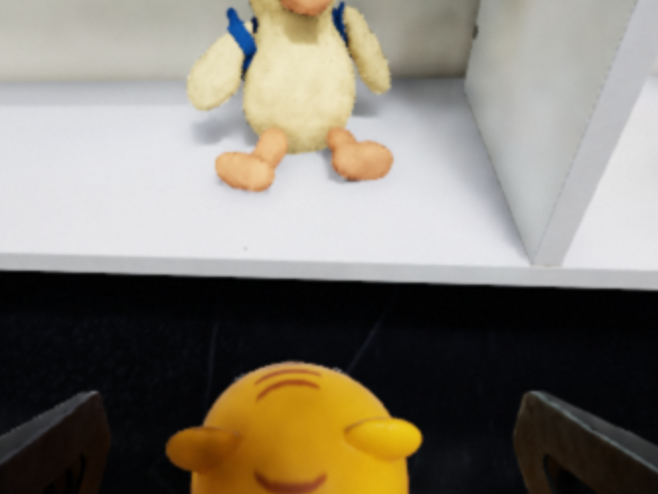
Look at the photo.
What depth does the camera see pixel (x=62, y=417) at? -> The depth is 7.5 centimetres.
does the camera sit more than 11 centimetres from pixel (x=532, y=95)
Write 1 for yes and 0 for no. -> 1
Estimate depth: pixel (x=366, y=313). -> Depth: 31.2 centimetres.
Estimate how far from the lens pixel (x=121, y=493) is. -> Depth: 21.8 centimetres.
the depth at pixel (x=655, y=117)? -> I'd say 31.8 centimetres.
